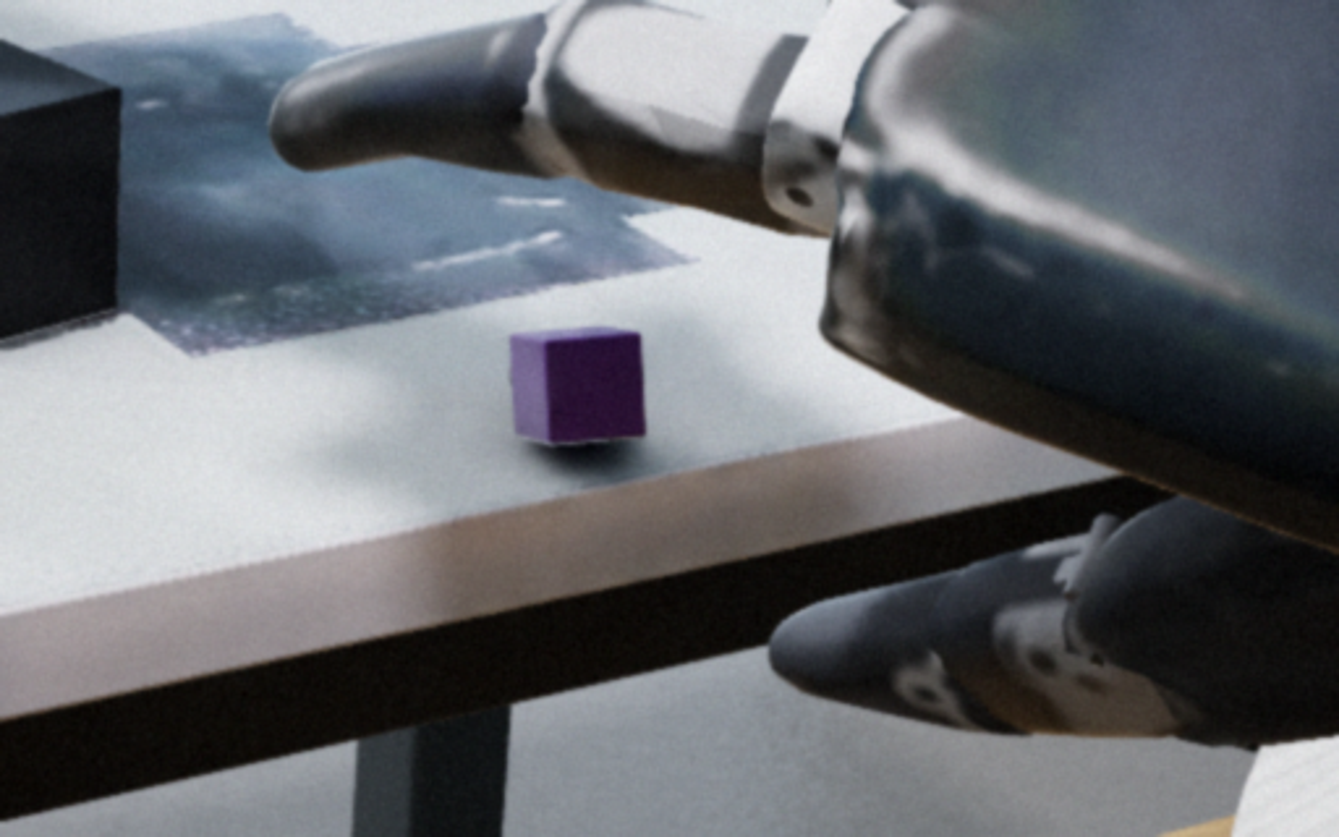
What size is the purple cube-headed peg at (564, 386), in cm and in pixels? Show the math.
Physical size ≈ 2.2 cm
Opposite edges: (512, 389), (643, 382)
Apparent size = √((643 − 512)² + (389 − 382)²) = 131 px
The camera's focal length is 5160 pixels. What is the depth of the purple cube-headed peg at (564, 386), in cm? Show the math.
Depth = focal length × physical size ÷ apparent size = 5160 × 2.2 ÷ 131 = 86.7 cm
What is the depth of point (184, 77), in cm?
99.5
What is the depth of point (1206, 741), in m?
0.562
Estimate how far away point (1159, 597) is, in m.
0.536
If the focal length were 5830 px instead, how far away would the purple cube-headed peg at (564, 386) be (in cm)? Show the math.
Depth = focal length × physical size ÷ apparent size = 5830 × 2.2 ÷ 131 = 97.9 cm
